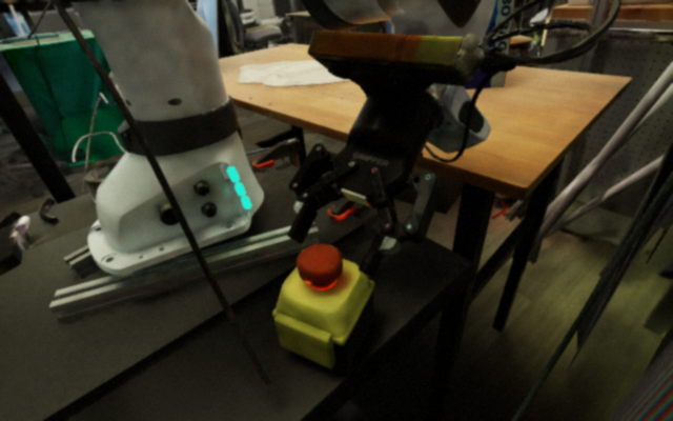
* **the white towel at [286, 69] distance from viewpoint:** 1009 mm
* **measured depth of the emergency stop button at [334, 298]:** 306 mm
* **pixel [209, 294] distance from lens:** 399 mm
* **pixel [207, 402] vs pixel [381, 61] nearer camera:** Pixel [381, 61]
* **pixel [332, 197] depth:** 351 mm
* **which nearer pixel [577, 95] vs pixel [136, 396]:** Pixel [136, 396]
